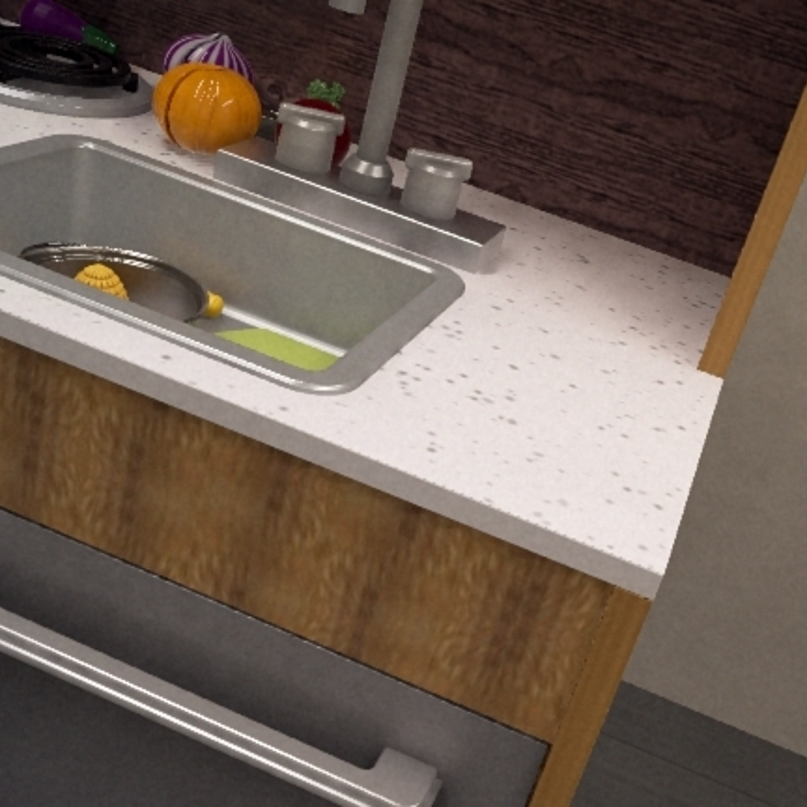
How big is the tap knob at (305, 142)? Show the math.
Actual span ~ 3.7 cm
Endpoints: (299, 171), (313, 108)
Span in pixels = sqrt((313 - 299)**2 + (171 - 108)**2) = 65 px
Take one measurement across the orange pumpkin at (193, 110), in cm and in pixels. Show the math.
Actual span ~ 6.0 cm
Endpoints: (159, 126), (252, 85)
Span in pixels = sqrt((252 - 159)**2 + (126 - 85)**2) = 102 px
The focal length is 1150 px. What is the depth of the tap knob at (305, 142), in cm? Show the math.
Distance = focal length * actual span / span in pixels = 1150 * 3.7 / 65 = 65.5 cm
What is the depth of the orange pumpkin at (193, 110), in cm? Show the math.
Distance = focal length * actual span / span in pixels = 1150 * 6.0 / 102 = 67.6 cm
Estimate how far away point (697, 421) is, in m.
0.55
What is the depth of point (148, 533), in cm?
48.3
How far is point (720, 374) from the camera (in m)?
0.60
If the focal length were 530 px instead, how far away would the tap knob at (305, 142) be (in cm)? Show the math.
Distance = focal length * actual span / span in pixels = 530 * 3.7 / 65 = 30.2 cm
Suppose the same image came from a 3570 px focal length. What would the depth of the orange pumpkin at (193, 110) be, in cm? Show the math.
Distance = focal length * actual span / span in pixels = 3570 * 6.0 / 102 = 210.0 cm
